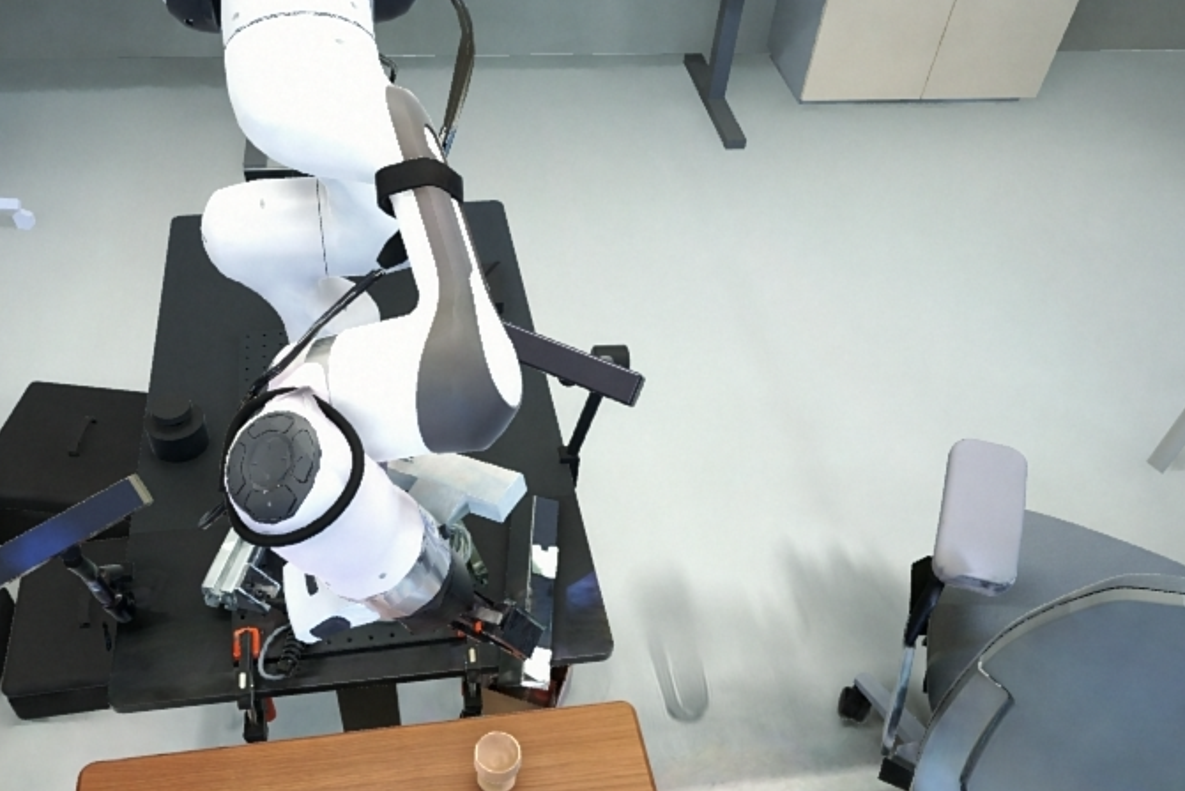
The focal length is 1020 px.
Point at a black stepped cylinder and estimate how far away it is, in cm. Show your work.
Location: (188, 425)
Endpoints: (166, 393), (186, 461)
Apparent size = √((186 − 166)² + (461 − 393)²) = 71 px
True size ≈ 9.8 cm
Distance from the camera = focal length × true size / apparent size = 1020 × 9.8 / 71 = 140.8 cm
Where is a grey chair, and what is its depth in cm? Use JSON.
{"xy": [1070, 781], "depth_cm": 117.9}
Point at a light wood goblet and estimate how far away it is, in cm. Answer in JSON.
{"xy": [503, 754], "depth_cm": 105.6}
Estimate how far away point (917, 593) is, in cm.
161.5
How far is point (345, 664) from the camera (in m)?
1.215
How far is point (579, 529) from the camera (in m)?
1.369
